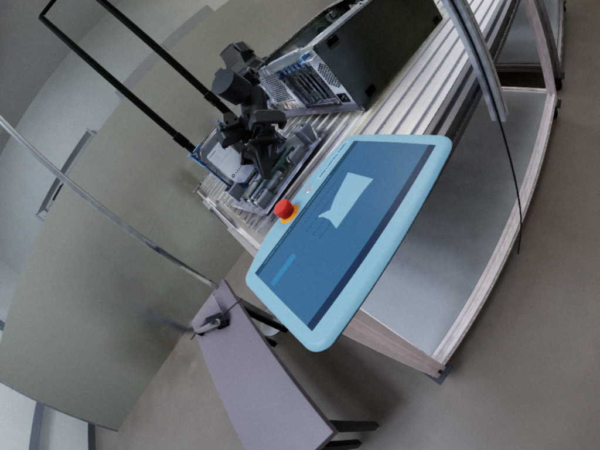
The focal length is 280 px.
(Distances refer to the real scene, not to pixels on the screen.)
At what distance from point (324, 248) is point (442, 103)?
307 millimetres

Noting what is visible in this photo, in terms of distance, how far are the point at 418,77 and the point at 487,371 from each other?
0.797 m

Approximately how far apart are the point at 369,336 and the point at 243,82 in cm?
49.5

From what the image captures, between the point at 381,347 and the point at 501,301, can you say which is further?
the point at 501,301

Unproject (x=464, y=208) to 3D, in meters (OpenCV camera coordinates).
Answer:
(0.539, -0.053, 0.815)

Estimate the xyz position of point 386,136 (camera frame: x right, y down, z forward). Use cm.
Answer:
(12.7, -13.0, 38.6)

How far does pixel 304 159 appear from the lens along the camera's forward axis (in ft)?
1.784

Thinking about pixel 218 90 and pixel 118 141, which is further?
pixel 118 141

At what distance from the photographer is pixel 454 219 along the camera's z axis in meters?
0.821

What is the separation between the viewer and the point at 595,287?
48.3 centimetres

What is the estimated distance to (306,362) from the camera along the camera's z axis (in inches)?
41.73

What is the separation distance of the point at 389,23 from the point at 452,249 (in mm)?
650

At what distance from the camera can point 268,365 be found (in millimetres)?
713

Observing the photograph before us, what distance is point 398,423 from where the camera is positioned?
0.687 meters

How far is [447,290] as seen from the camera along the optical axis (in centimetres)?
71.4

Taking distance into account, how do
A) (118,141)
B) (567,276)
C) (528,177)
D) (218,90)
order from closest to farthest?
(218,90) < (567,276) < (528,177) < (118,141)

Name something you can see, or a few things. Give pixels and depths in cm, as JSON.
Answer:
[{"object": "ram stick", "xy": [279, 173], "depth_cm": 53.8}, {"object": "grey parts holder tray", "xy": [303, 143], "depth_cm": 59.3}, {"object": "teach pendant", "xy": [312, 269], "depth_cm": 33.1}, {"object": "open computer case", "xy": [367, 55], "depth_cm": 48.9}]

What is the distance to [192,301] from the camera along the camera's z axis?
1.792 metres
